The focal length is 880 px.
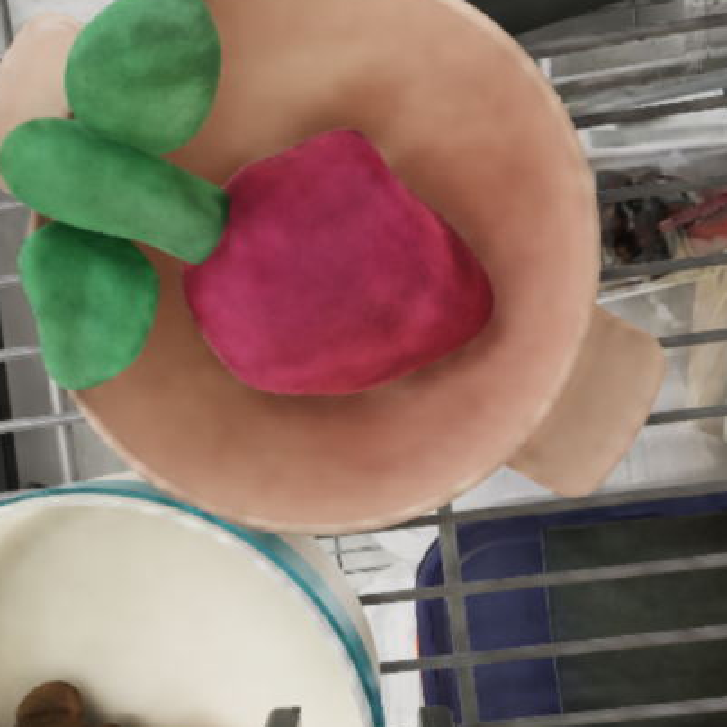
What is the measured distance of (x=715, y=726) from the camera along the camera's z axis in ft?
1.96

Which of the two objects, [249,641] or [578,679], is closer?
[249,641]

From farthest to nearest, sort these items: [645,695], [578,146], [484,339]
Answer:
[645,695], [484,339], [578,146]

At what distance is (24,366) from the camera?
1000mm

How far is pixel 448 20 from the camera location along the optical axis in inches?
7.43

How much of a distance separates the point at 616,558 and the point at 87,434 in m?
0.63

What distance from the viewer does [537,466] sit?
0.607 feet

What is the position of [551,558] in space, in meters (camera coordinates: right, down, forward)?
(0.128, 0.133, 0.595)

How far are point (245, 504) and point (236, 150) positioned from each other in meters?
0.10

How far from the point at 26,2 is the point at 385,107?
91.2 cm

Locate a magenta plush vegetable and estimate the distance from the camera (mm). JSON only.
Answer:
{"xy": [351, 243], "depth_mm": 187}

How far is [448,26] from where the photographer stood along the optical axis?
19.1 cm

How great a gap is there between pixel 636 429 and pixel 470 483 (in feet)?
0.12

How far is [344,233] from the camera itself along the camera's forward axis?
0.612 feet

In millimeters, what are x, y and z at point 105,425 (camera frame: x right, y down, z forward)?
(-55, 13, 189)

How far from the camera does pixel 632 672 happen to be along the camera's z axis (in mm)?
596

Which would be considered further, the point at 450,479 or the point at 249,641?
the point at 249,641

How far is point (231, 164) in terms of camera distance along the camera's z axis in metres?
0.23
